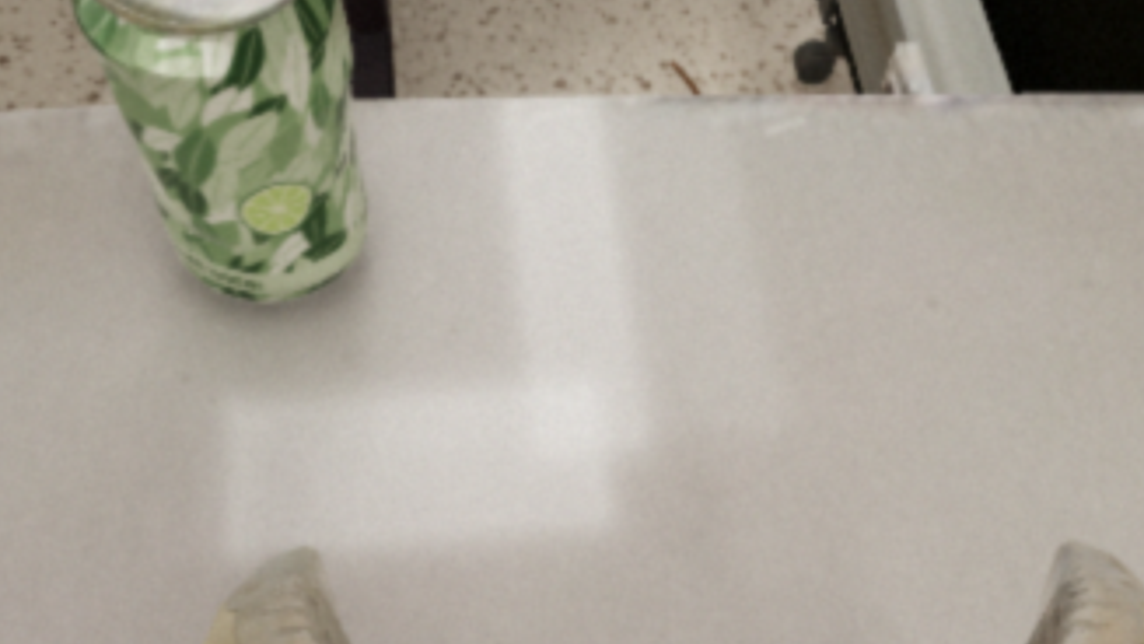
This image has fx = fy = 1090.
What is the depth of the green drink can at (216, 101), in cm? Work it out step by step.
Physical span: about 5.5 cm
Edges: (122, 112), (349, 88)
Apparent span = sqrt((349 - 122)^2 + (112 - 88)^2) = 228 px
Depth = focal length * physical span / apparent span = 1090 * 5.5 / 228 = 26.3 cm
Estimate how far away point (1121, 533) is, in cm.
36.8
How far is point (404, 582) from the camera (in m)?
0.325
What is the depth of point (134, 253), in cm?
35.8
